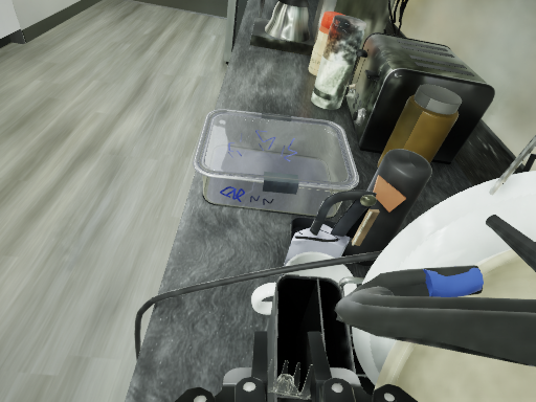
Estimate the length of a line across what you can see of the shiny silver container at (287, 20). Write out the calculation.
Actual span ≈ 13.1 cm
Endpoints: (270, 20), (307, 20)
Span in the image = 307 − 270 = 37 px
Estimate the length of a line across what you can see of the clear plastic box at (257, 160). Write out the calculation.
Actual span ≈ 26.7 cm
Endpoints: (194, 153), (357, 173)
Span in the image = √((357 − 194)² + (173 − 153)²) = 164 px
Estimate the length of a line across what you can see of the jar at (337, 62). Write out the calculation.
Actual span ≈ 8.3 cm
Endpoints: (321, 57), (353, 67)
Span in the image = √((353 − 321)² + (67 − 57)²) = 34 px
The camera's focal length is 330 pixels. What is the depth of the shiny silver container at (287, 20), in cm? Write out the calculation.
Depth = focal length × actual span / span in the image = 330 × 13.1 / 37 = 116.8 cm
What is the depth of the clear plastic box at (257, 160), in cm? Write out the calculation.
Depth = focal length × actual span / span in the image = 330 × 26.7 / 164 = 53.7 cm
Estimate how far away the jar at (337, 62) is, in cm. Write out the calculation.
Depth = focal length × actual span / span in the image = 330 × 8.3 / 34 = 80.6 cm
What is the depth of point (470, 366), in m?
0.20
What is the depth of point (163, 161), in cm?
198.6
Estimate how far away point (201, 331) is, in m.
0.40
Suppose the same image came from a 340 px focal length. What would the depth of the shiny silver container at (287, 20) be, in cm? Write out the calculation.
Depth = focal length × actual span / span in the image = 340 × 13.1 / 37 = 120.4 cm
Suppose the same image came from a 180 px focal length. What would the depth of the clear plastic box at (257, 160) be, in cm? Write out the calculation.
Depth = focal length × actual span / span in the image = 180 × 26.7 / 164 = 29.3 cm
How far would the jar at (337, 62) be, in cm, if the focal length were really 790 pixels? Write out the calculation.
Depth = focal length × actual span / span in the image = 790 × 8.3 / 34 = 192.9 cm
